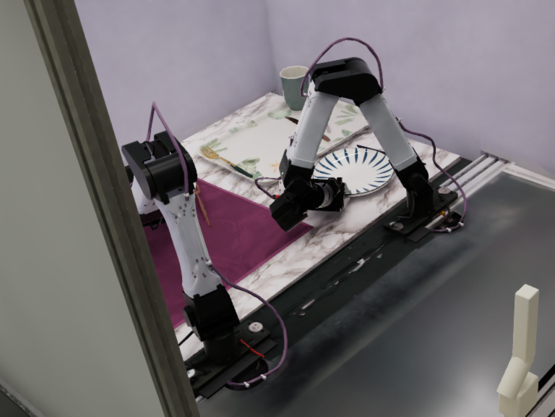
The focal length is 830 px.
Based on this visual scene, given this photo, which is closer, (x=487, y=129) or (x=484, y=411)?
(x=484, y=411)

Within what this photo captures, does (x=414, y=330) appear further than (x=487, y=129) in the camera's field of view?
No

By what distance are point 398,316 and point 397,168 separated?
1.136 feet

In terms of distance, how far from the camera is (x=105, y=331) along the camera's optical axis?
3.427ft

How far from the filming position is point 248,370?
157.2cm

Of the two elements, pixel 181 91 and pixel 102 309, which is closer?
pixel 102 309

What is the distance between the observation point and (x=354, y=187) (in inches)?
80.46

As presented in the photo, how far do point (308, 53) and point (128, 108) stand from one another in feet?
1.855

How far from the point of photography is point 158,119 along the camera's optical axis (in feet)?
7.603

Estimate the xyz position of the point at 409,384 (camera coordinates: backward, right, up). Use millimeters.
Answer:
(-1485, 235, -314)

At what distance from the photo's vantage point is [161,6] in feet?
7.226

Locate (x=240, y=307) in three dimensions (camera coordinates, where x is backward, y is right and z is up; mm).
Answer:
(-1725, -77, -204)

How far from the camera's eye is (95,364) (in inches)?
45.73

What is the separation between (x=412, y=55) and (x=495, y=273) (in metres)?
0.685

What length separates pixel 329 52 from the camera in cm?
237.3

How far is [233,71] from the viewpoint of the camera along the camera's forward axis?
2453 mm

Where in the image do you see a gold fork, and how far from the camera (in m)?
[238,168], 2.181 m

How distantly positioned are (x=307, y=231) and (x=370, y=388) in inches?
20.36
